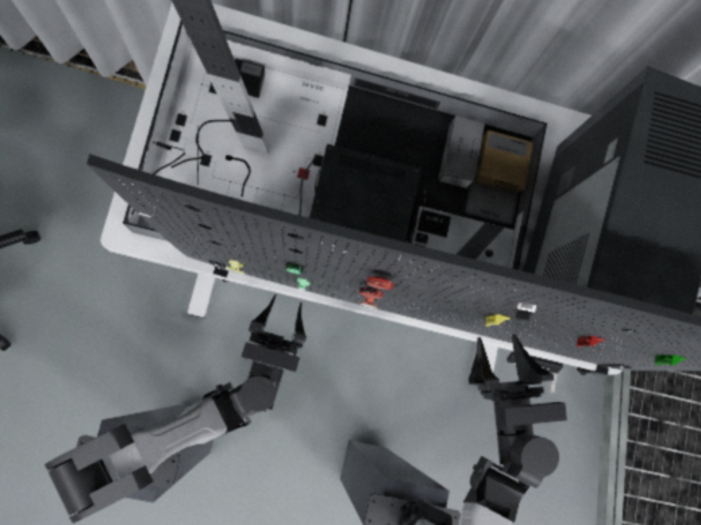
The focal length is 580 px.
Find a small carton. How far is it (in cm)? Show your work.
Location: (496, 165)
Opposite edges: (497, 187), (510, 136)
Span in pixels = √((510 - 497)² + (187 - 136)²) = 53 px
True span ≈ 11.7 cm
Distance = focal length · true span / span in pixels = 580 · 11.7 / 53 = 128.0 cm
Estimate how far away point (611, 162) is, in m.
1.043
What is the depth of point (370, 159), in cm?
121.7
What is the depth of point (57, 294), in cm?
199.0
